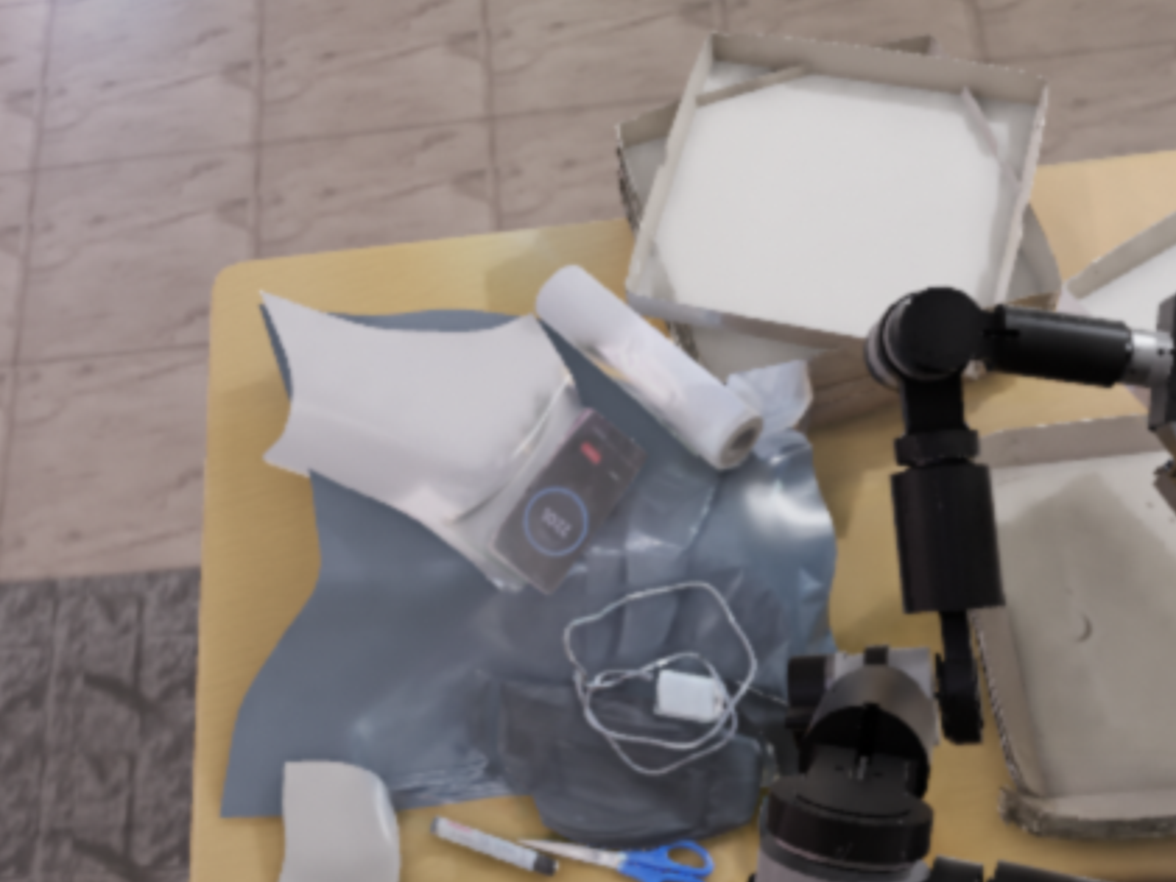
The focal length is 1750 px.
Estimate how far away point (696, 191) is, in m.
1.792
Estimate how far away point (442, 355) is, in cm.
171.0
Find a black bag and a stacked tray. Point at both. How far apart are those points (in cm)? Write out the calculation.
Black bag: pixel (685, 808), depth: about 159.1 cm
Stacked tray: pixel (730, 224), depth: about 176.6 cm
Offset across the image: about 56.0 cm
Depth offset = 176.6 - 159.1 = 17.5 cm
Distance = sqrt(offset across the image^2 + depth offset^2) = sqrt(56.0^2 + 17.5^2) = 58.7 cm
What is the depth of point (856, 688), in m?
1.182
